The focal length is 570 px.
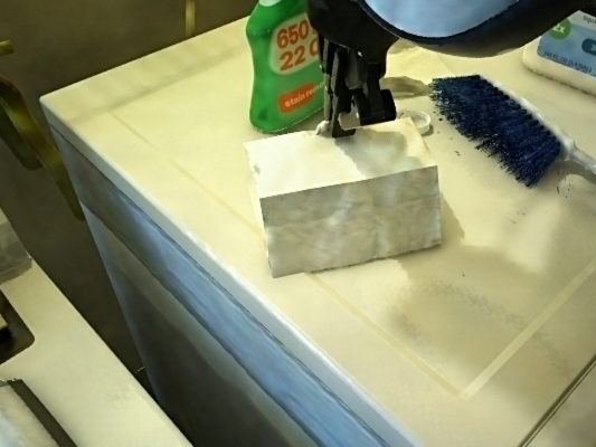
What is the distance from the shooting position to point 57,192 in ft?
3.728

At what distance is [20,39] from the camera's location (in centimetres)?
94.4

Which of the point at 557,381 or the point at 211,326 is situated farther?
the point at 211,326

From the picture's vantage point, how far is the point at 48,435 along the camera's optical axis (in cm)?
46.8

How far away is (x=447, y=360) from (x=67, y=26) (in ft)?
2.869

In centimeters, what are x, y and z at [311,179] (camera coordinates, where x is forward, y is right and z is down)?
(47.2, 1.1, -3.6)

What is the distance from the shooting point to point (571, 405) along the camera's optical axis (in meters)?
0.385

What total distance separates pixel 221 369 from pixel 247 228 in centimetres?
22.2

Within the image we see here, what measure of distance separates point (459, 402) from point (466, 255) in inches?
5.64

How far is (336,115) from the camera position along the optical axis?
0.474 metres

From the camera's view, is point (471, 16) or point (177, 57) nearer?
point (471, 16)

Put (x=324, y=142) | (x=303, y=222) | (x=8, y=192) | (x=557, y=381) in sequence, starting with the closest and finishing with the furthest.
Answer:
(x=557, y=381)
(x=303, y=222)
(x=324, y=142)
(x=8, y=192)

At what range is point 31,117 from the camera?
867mm

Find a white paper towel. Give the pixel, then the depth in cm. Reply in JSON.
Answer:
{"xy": [378, 212], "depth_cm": 48.1}

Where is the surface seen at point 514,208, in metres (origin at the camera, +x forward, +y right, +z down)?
(0.531, 0.201, -0.014)

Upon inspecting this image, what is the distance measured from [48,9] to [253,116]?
1.763 feet

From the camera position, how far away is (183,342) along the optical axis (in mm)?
743

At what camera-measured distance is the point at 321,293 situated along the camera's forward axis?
0.462 m
